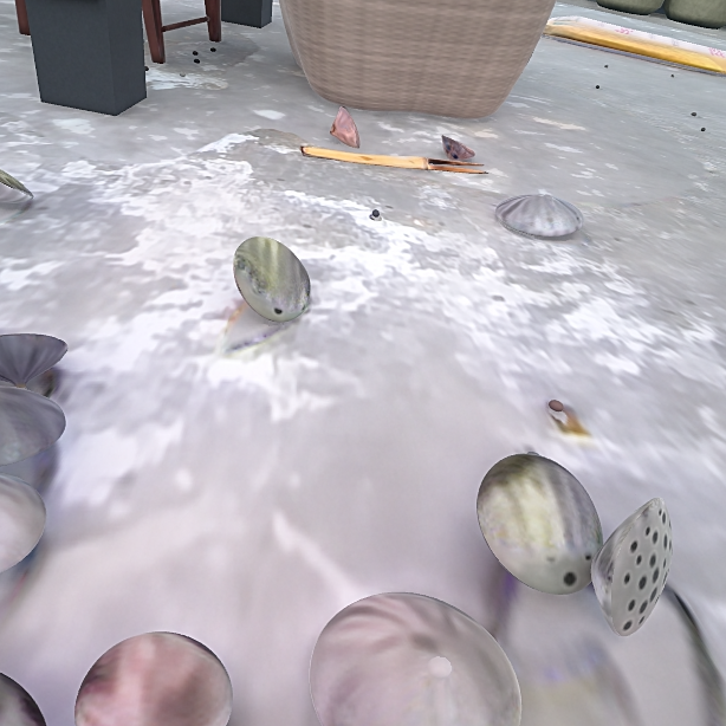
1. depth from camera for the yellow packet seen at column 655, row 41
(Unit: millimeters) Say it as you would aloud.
Two thousand six hundred eighty-two millimetres.
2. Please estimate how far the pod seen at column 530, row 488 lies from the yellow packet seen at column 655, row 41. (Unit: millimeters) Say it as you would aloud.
Two thousand eight hundred ninety-seven millimetres.
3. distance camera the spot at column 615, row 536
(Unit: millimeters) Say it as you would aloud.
Four hundred three millimetres.
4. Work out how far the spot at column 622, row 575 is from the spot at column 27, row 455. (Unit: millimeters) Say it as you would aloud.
Four hundred eight millimetres.
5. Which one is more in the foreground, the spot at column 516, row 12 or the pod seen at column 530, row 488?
The pod seen at column 530, row 488.
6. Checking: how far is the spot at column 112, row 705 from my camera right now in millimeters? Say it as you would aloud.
Three hundred four millimetres.
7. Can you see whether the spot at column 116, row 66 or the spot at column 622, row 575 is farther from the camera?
The spot at column 116, row 66.
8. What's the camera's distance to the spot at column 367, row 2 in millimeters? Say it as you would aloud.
One thousand one hundred ninety-seven millimetres.
